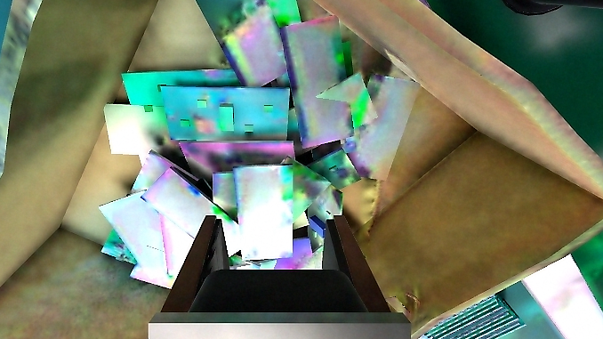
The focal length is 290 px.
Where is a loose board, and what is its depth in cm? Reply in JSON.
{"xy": [263, 197], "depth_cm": 13.8}
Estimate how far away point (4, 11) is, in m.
0.134
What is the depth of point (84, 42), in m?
0.094
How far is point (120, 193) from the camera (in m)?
0.179
